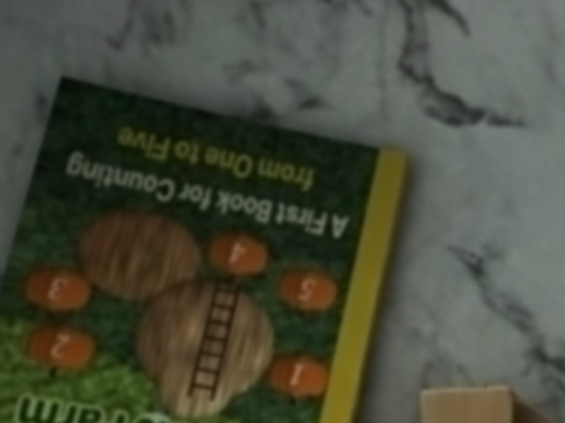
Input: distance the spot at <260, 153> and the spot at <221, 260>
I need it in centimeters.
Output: 4.3cm
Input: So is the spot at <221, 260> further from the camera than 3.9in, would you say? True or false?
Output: True
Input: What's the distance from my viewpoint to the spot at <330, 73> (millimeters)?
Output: 248mm
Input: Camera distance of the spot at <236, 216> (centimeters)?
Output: 23.3cm
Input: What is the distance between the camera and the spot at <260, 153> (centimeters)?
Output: 23.7cm
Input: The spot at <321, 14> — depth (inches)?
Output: 10.1in
